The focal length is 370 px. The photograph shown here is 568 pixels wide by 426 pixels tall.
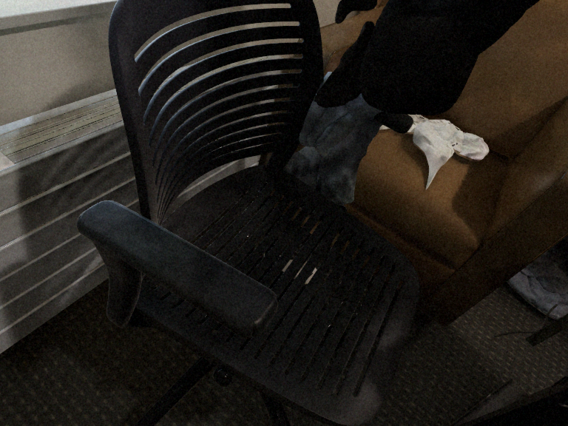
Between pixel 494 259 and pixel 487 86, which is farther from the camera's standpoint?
pixel 487 86

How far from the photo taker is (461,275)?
1061 mm

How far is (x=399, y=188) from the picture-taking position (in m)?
1.051

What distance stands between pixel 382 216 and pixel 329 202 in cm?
30.9

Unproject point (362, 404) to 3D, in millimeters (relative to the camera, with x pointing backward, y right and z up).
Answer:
(-567, 115, -288)

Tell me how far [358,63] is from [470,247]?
0.630 meters

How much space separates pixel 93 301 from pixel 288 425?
2.073ft

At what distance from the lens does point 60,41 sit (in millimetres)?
606

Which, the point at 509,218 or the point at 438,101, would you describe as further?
the point at 509,218

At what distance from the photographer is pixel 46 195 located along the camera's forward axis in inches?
23.66

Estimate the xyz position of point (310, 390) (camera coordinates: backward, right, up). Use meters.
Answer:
(-0.552, 0.037, -0.264)

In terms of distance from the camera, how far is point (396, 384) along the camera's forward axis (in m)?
1.110

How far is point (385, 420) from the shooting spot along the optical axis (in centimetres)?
102.8

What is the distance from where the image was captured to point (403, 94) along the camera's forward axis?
0.529 m

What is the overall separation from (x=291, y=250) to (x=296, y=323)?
0.486 ft

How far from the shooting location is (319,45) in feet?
2.198

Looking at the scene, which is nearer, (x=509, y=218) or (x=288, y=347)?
(x=288, y=347)
